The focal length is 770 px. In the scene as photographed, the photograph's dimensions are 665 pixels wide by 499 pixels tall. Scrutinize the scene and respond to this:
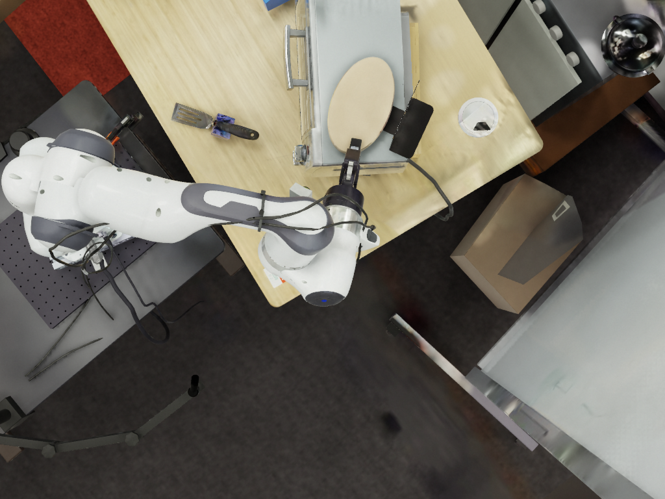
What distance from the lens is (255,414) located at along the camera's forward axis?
9.086 ft

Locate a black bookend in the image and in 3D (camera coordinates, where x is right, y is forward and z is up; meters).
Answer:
[402, 144], at (0.144, 1.573, 0.214)

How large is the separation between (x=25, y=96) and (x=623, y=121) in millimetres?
2162

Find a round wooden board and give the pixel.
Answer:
(354,118)

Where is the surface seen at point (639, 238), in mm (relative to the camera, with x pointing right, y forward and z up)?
(886, 2227, 33)

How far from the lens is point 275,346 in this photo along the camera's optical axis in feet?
9.096

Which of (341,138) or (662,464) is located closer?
(662,464)

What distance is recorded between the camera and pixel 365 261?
277.3cm

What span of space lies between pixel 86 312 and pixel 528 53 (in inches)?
56.30

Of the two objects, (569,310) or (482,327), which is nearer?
(569,310)

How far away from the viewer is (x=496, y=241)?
243.1 cm

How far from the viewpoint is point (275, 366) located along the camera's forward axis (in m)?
2.771

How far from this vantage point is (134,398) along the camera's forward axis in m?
2.777

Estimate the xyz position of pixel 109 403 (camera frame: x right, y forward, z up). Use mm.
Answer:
(-803, 2778, -555)

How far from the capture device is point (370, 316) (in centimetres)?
276.9

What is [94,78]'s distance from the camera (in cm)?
279.7

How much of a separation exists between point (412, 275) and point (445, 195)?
97.3 centimetres

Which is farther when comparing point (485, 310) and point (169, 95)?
point (485, 310)

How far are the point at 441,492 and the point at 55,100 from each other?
1981mm
